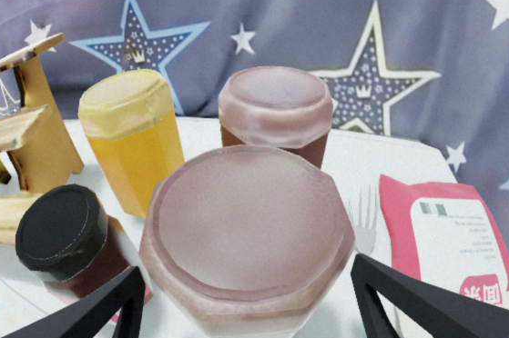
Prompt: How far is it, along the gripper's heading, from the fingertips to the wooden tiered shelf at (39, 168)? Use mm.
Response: Approx. 94 millimetres

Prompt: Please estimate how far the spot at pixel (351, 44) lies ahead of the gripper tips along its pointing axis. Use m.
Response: Approx. 0.188 metres

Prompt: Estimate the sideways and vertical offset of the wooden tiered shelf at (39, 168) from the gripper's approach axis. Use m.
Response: Left: 0.185 metres, then up: 0.017 metres

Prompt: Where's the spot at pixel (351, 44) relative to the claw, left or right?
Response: Right

